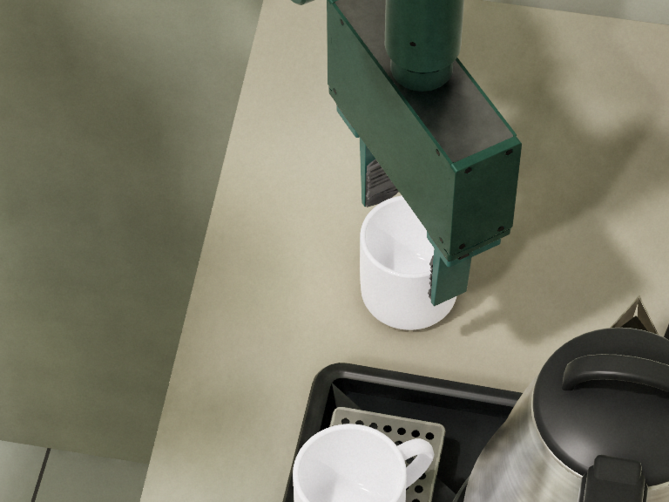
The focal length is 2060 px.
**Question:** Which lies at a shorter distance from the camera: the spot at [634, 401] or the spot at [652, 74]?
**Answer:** The spot at [634, 401] is in front.

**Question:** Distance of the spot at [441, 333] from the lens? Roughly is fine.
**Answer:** Estimated at 1.4 meters.

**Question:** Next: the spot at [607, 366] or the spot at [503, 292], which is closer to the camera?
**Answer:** The spot at [607, 366] is closer.

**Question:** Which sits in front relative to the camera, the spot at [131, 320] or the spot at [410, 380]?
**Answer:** I'd say the spot at [410, 380].

